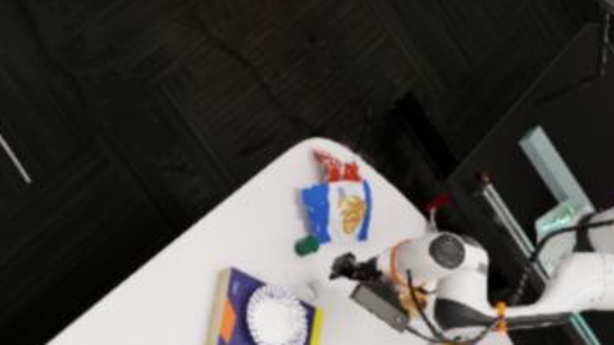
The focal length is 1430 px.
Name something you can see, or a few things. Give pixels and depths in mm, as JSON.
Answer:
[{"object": "blue snack bag", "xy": [347, 206], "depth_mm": 3090}, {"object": "patterned bowl", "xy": [287, 333], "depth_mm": 2865}, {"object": "red chips bag", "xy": [335, 172], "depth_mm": 3096}]

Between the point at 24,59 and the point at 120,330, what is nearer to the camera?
the point at 120,330

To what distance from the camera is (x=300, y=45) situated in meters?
4.340

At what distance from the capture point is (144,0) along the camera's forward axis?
13.107 feet

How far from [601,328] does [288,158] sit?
0.923 metres

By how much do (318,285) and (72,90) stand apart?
1.095 meters

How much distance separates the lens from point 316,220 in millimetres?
3043

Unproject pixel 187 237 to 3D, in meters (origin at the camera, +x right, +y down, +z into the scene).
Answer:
(-0.238, 0.130, 2.846)

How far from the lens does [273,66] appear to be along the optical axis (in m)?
4.239

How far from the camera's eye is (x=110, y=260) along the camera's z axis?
3.658 metres

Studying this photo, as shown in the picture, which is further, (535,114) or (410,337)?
(535,114)

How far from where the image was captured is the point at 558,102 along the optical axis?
3.614 m

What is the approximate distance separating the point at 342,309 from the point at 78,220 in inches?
35.10

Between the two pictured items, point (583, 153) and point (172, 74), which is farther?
point (172, 74)

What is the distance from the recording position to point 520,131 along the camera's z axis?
348.2cm

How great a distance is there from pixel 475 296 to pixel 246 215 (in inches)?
21.41

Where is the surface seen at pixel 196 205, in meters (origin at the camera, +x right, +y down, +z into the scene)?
(-0.302, 0.089, 3.893)

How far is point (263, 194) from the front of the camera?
3.009 m
